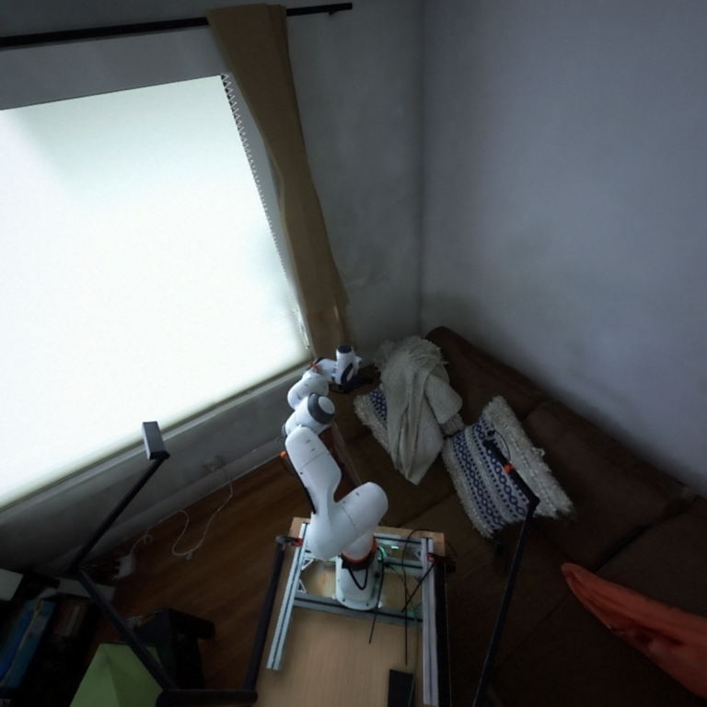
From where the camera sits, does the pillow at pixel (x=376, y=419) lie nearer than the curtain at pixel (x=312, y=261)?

no

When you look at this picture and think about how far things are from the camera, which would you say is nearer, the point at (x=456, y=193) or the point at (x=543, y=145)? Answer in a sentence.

I'd say the point at (x=543, y=145).

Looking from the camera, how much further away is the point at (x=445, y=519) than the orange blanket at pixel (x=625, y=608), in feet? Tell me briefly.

Roughly 1.2 feet.

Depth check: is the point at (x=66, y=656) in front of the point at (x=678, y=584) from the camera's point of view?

no

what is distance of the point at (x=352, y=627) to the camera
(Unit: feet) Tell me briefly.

Close to 3.3 feet.

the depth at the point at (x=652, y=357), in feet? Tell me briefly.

About 3.6 feet.

